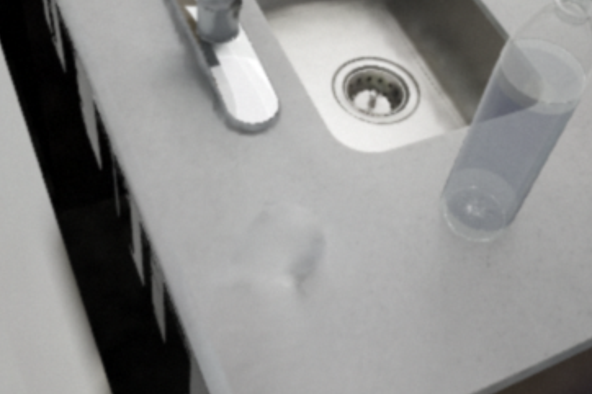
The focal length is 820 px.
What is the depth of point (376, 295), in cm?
71.3
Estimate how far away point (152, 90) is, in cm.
80.8
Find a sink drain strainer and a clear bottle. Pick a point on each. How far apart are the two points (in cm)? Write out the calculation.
Sink drain strainer: at (380, 80), depth ≈ 112.3 cm
Clear bottle: at (504, 159), depth ≈ 67.4 cm
Gap across the image ≈ 14.6 cm
Depth gap = 112.3 - 67.4 = 44.9 cm
Distance = √(gap across the image² + depth gap²) = √(14.6² + 44.9²) = 47.2 cm
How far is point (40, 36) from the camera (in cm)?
130.8
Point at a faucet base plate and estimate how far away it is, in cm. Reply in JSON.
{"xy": [229, 71], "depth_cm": 82.4}
